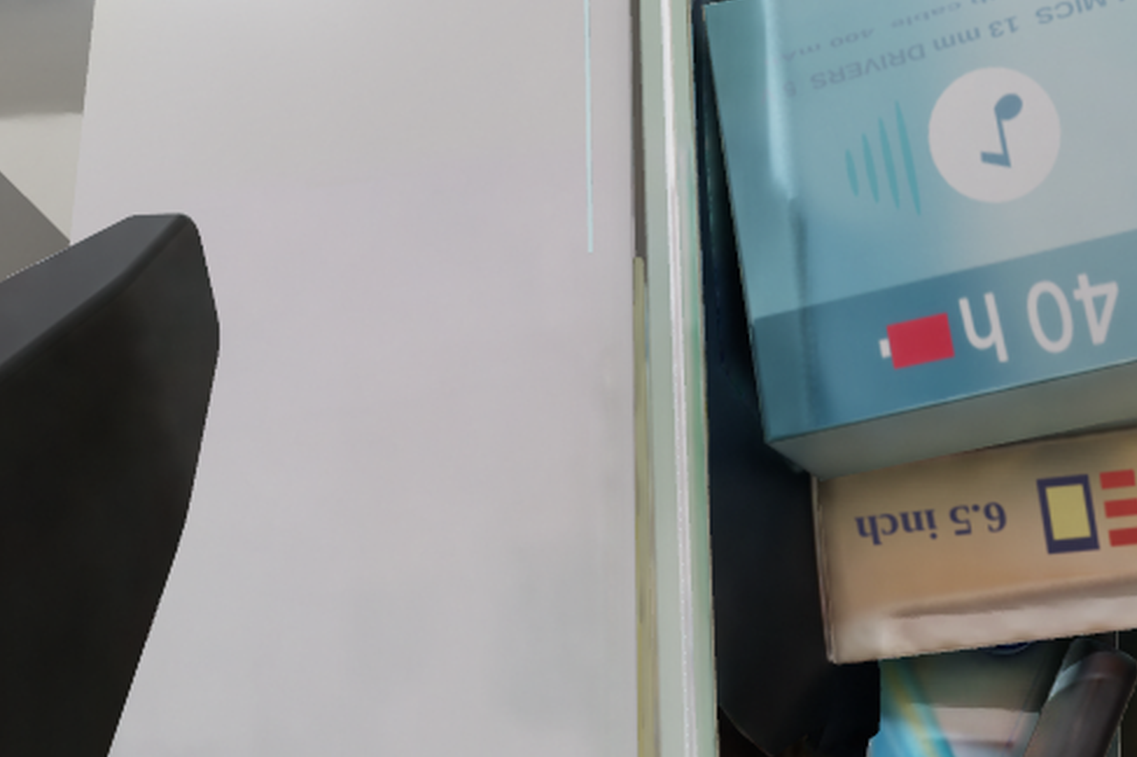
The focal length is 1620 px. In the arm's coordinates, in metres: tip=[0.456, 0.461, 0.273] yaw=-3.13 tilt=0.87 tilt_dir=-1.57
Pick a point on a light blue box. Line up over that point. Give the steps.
Light blue box: at (1082, 167)
Going straight down, the gripper lands at: (743, 657)
Error right in the picture ~ 0.068 m
Error up in the picture ~ 0.084 m
Picture right, in the arm's axes = (cos(yaw), sin(yaw)) = (cos(-3.13), sin(-3.13)) = (-1.000, -0.012)
Picture up, in the arm's axes = (-sin(yaw), cos(yaw)) = (0.012, -1.000)
Move = error right * picture right + error up * picture up = 0.068 * (-1.000, -0.012) + 0.084 * (0.012, -1.000) = (-0.067, -0.085) m
New position = tip + move = (0.456, 0.461) + (-0.067, -0.085) = (0.389, 0.376) m
Length of the move = sqrt((-0.067)**2 + (-0.085)**2) = 0.108 m
Lined up before moving (within 0.02 m)? 0.108 >= 0.02, so no
